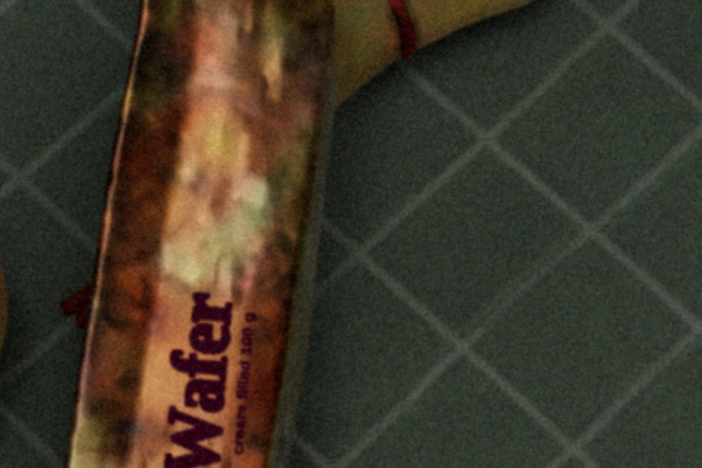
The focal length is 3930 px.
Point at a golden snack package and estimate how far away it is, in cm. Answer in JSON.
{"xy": [182, 456], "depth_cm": 92.5}
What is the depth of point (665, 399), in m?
0.989
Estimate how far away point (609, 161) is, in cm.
101.8
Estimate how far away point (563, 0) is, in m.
1.038
